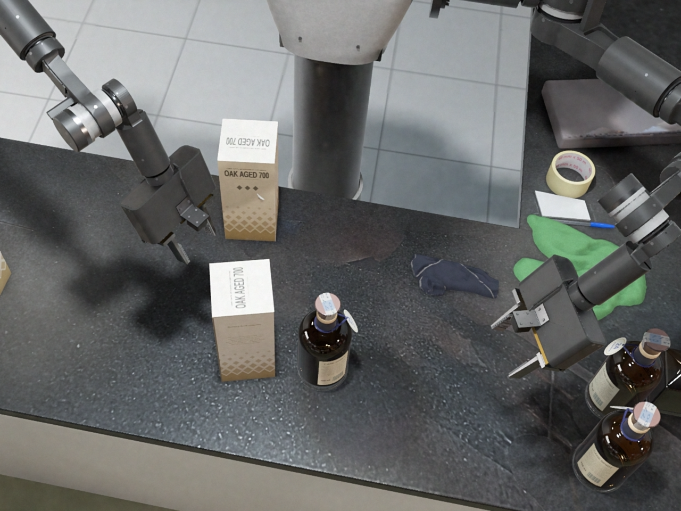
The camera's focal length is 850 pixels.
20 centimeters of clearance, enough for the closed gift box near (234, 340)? yes
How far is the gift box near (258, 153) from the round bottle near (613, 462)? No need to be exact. Best guess: 80 centimeters.
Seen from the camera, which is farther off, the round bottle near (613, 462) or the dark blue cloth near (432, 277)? The dark blue cloth, by depth.
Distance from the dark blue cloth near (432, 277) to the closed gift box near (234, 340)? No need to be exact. The distance is about 45 centimeters.
